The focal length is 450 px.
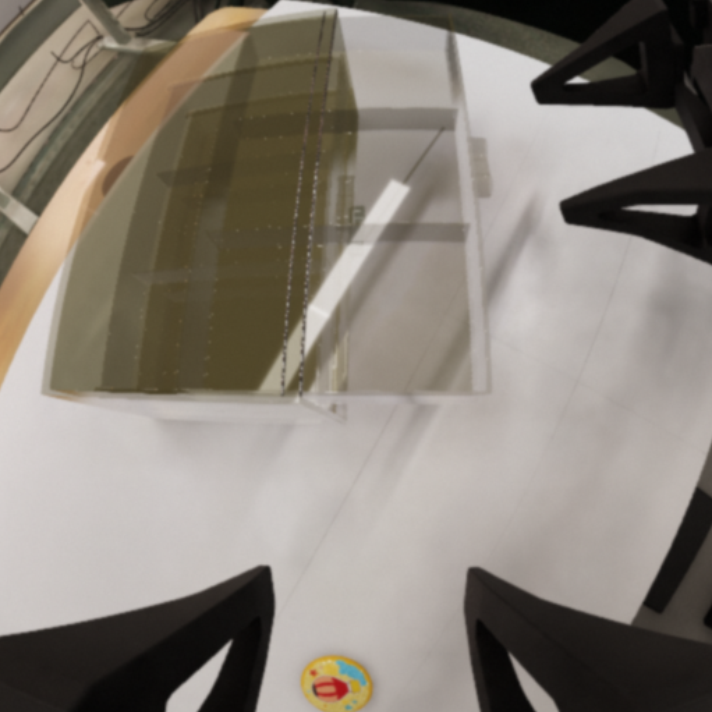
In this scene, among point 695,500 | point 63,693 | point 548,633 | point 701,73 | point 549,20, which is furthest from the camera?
point 549,20

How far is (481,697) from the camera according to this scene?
0.255 ft

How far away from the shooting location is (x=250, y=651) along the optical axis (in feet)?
0.28

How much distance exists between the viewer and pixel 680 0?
2.107 ft

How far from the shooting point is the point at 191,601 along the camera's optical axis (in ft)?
0.23

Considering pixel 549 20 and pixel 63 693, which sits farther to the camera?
pixel 549 20

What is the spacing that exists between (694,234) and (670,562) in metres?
0.62

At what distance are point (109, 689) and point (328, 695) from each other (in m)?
0.24

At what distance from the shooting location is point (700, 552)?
511 mm

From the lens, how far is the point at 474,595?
9.2 centimetres

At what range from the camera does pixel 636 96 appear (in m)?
0.17

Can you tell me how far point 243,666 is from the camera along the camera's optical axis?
8.2cm

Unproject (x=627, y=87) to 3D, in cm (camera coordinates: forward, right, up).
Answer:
(16.6, 13.3, 13.5)

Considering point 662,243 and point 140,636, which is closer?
point 140,636

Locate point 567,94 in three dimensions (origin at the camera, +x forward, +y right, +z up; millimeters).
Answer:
(173, 100, 126)

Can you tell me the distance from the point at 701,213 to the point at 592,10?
49.12 inches

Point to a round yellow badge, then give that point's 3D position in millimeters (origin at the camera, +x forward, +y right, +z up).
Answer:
[330,687], at (217, -18, -197)

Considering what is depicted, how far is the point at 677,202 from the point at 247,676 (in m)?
0.19

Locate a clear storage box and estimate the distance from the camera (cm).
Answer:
(237, 254), 17.7 cm
